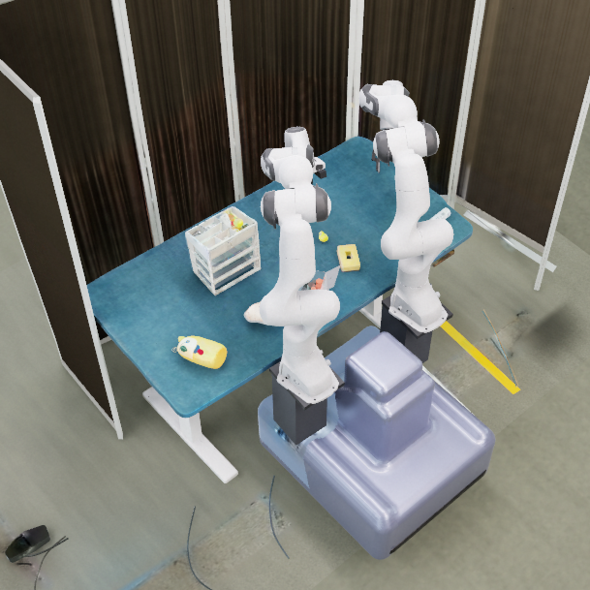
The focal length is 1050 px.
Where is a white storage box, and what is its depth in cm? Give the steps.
Pixel: (214, 248)
Edges: (209, 219), (243, 279)
Span in pixels = √((243 − 209)² + (279 − 219)²) = 69 px
True span ≈ 25.7 cm
Distance from the camera = focal length × true span / span in pixels = 1050 × 25.7 / 69 = 391.1 cm
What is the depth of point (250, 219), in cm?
376.2
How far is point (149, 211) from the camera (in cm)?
421.6
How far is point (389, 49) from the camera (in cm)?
415.0
